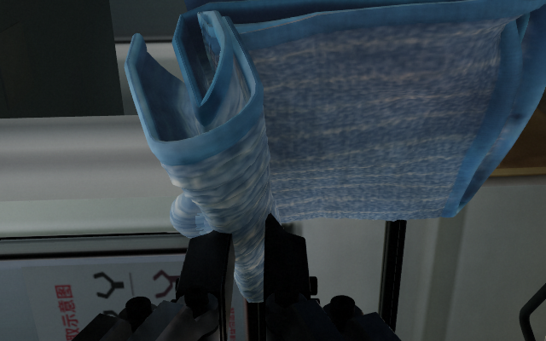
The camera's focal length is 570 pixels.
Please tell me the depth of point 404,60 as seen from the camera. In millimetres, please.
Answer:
153 mm.
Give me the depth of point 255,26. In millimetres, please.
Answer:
144 mm.
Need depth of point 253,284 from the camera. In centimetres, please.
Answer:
22.5 cm.
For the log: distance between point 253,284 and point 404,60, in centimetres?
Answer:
11.3 cm.
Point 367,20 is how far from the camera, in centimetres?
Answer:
14.0 cm.
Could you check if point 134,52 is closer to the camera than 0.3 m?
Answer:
Yep.
